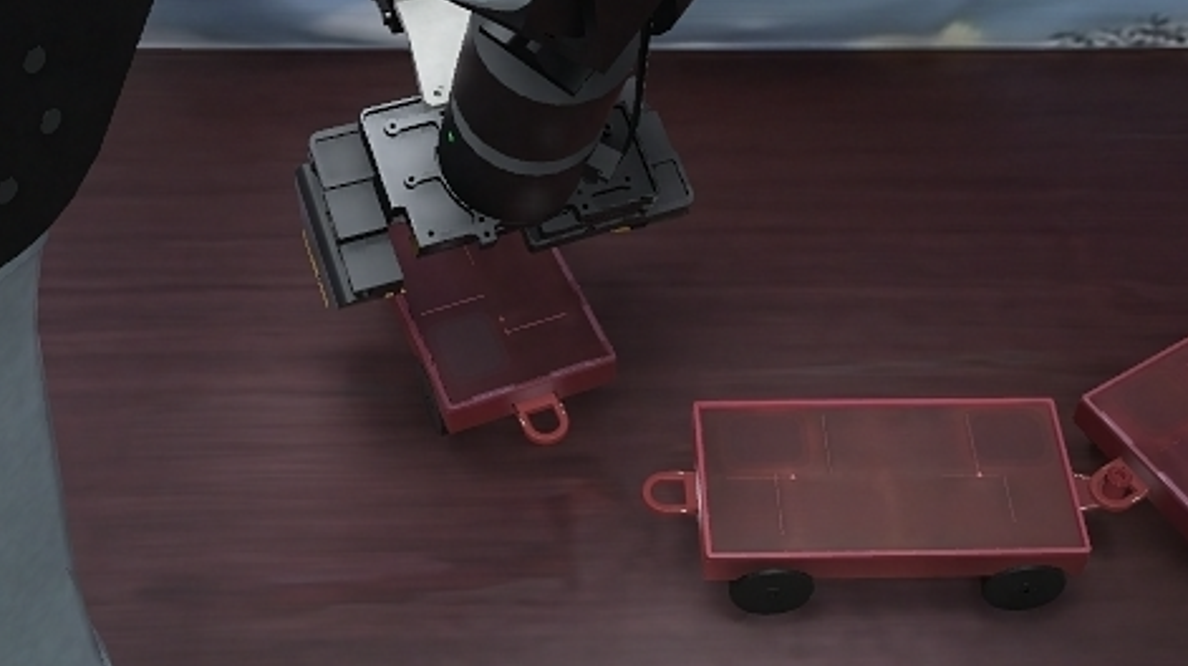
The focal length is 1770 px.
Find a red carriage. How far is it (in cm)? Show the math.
Position in the image: (952, 520)
Opposite edges: (651, 509), (1094, 501)
Size in pixels = √((1094 - 651)² + (509 - 501)²) = 443 px
Real size ≈ 17.8 cm
Distance = focal length · real size / size in pixels = 1770 · 17.8 / 443 = 71.1 cm
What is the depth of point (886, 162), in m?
0.876
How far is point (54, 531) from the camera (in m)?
0.431
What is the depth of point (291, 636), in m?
0.687
